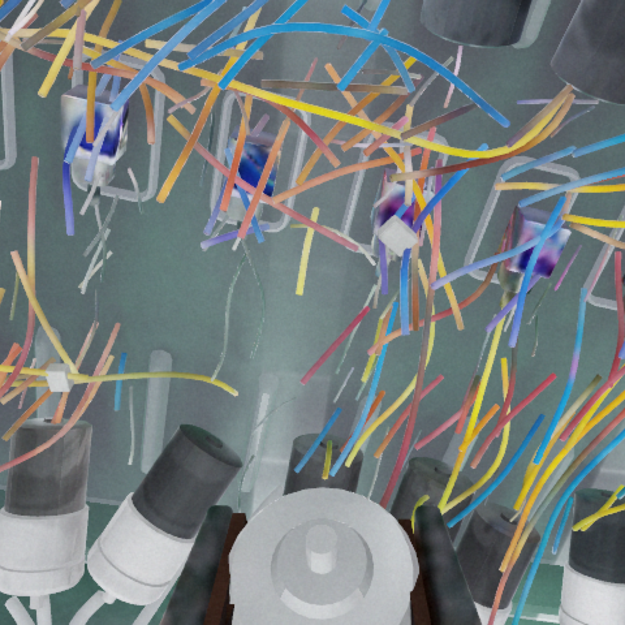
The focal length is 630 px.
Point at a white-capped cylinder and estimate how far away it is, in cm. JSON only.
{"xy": [147, 538], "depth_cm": 19.0}
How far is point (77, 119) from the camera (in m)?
0.151
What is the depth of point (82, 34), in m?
0.136
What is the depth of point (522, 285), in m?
0.159
